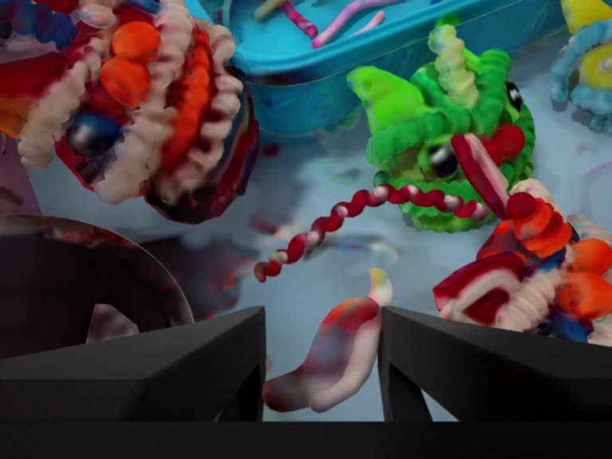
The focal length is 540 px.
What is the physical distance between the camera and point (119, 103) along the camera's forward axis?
0.618ft

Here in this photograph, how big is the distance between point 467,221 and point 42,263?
0.190 metres

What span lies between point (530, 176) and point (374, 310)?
181 millimetres

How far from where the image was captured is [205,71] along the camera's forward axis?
0.200 meters

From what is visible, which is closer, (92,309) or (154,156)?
(154,156)

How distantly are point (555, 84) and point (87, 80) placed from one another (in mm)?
236

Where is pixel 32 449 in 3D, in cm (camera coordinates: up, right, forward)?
(-1.4, -1.8, 3.4)

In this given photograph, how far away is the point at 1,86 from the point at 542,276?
19.1 cm

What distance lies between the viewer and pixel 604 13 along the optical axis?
273mm

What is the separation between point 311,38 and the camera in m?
0.345

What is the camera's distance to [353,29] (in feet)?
1.141

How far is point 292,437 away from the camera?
3.5 centimetres

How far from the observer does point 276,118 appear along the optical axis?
0.918 ft

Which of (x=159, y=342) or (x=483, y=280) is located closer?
(x=159, y=342)

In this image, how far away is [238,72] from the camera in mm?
233

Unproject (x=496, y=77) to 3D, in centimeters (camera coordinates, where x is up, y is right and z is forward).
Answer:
(6.8, 8.6, 24.1)

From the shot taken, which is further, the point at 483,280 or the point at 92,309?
the point at 92,309

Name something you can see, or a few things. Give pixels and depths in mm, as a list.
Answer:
- multicolour snippet (332, 378): 107 mm
